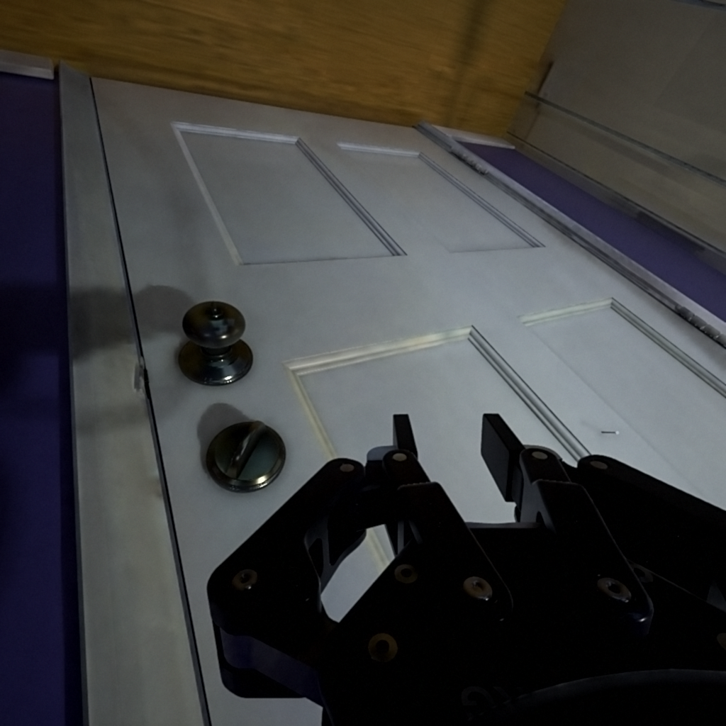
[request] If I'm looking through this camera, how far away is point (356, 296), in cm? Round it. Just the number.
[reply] 49
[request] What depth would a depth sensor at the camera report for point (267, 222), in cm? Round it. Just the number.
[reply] 59
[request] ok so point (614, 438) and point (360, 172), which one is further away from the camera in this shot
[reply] point (360, 172)
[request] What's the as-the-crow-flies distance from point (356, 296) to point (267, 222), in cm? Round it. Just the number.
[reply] 22
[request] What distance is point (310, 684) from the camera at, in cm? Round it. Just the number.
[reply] 7
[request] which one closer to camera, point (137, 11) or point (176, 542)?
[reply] point (176, 542)
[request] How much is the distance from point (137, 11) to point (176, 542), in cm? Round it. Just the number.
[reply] 107
